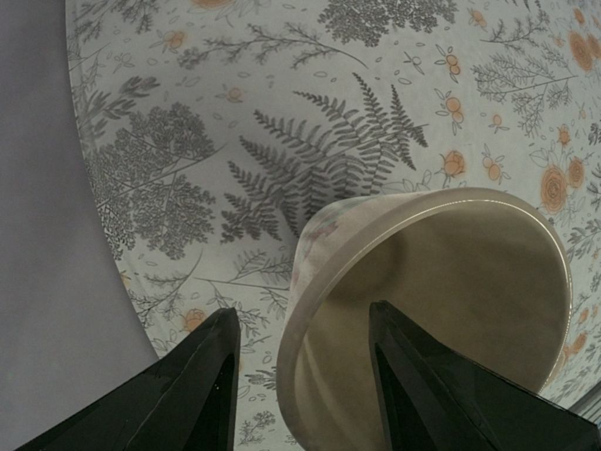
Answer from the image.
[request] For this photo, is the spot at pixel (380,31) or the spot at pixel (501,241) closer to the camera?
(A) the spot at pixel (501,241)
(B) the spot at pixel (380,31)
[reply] A
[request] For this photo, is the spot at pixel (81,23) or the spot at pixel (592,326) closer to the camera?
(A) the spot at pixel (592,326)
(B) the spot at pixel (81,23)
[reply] B
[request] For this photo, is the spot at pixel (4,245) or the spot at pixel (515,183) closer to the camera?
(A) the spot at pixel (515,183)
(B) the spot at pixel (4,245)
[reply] B
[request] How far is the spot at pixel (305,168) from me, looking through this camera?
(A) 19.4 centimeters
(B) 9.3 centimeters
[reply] A
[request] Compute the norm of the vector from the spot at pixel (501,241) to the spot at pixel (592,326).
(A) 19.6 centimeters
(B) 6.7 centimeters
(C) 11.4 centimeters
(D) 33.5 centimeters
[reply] D
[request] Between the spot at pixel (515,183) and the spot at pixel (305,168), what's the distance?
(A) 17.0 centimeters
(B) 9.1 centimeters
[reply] A
